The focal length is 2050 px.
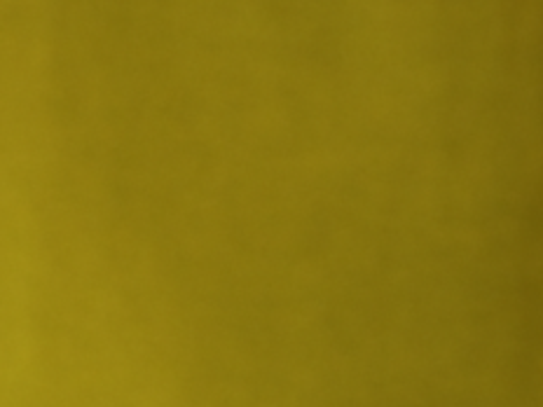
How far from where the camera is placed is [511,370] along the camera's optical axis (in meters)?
0.193

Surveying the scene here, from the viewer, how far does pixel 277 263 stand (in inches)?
7.52

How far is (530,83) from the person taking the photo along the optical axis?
0.186 meters

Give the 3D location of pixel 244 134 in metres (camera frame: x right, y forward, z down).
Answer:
(-0.002, 0.188, -0.006)

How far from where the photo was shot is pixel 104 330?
0.641 ft

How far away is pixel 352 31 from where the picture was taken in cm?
18.4

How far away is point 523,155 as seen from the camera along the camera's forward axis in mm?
187

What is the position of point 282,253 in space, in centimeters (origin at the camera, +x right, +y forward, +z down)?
(0.1, 19.1, 0.5)

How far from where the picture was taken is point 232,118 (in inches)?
7.37

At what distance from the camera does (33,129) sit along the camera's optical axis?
190 millimetres

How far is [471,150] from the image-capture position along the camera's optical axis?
18.7 centimetres

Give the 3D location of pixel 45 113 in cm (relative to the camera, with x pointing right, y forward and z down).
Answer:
(-2.0, 19.0, -0.8)
